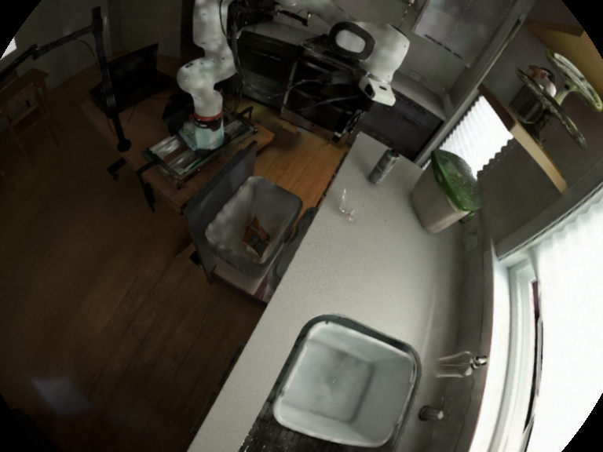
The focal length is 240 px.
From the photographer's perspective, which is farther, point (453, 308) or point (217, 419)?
point (453, 308)

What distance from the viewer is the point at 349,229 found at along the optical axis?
2.401 feet

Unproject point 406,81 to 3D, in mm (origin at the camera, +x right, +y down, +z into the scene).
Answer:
(1029, -1421, 1872)

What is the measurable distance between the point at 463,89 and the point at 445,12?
0.739 meters

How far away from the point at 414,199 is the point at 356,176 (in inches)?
9.98

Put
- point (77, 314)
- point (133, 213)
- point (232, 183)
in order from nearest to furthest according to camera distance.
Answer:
point (232, 183)
point (77, 314)
point (133, 213)

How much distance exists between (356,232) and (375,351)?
0.386 m

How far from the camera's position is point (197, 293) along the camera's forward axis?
4.392ft

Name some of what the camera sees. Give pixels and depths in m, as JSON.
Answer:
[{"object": "bin", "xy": [235, 214], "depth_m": 1.014}, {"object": "grey cylindrical container", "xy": [389, 160], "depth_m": 0.756}, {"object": "white basin", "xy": [352, 384], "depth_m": 0.680}]

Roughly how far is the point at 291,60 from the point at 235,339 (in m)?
2.346

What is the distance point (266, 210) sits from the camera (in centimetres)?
115.0

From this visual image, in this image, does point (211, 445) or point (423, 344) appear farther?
point (423, 344)

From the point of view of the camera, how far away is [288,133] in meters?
2.328

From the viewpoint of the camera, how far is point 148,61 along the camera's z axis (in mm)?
933

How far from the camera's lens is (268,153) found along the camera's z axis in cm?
210.5

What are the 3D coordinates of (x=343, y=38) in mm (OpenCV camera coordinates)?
(92, -412, 401)

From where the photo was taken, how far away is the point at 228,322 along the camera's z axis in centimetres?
130.6

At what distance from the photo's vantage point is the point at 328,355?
71.6 centimetres
